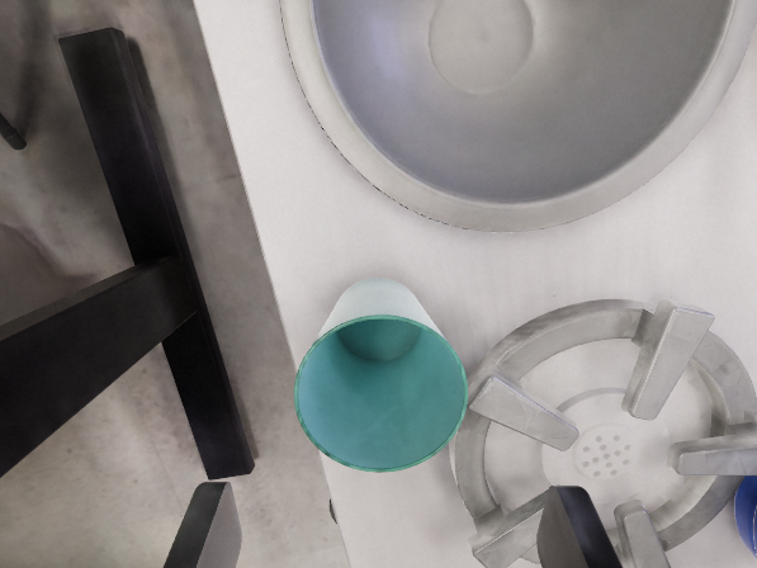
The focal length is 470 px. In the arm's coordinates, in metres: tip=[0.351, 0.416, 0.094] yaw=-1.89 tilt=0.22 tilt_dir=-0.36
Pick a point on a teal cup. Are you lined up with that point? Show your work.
Teal cup: pixel (415, 398)
Going straight down, the gripper lands at: (382, 342)
Error right in the image ≈ 0.011 m
Error up in the image ≈ -0.008 m
Image right, in the arm's axes = (cos(yaw), sin(yaw)) = (cos(-1.89), sin(-1.89)) = (-0.314, -0.949)
Image up, in the arm's axes = (-sin(yaw), cos(yaw)) = (0.949, -0.314)
Move = error right · image right + error up · image up = 0.011 · (-0.314, -0.949) + (-0.008) · (0.949, -0.314) = (-0.011, -0.008) m
Goal = tip + move = (0.351, 0.416) + (-0.011, -0.008) = (0.340, 0.408) m
Length of the move = √((-0.011)² + (-0.008)²) = 0.014 m
Lined up (within 0.02 m)? 0.014 < 0.02, so yes
